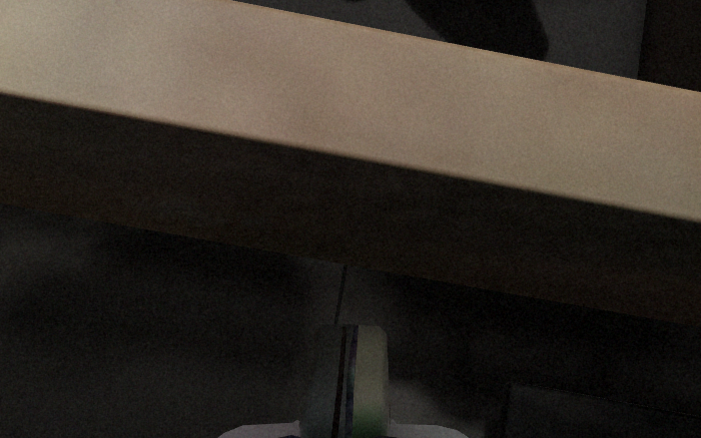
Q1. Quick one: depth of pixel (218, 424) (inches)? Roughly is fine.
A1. 39

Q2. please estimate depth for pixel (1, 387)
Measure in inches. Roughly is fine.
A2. 39

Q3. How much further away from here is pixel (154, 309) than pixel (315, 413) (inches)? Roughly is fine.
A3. 34

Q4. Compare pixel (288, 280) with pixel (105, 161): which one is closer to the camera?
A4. pixel (105, 161)

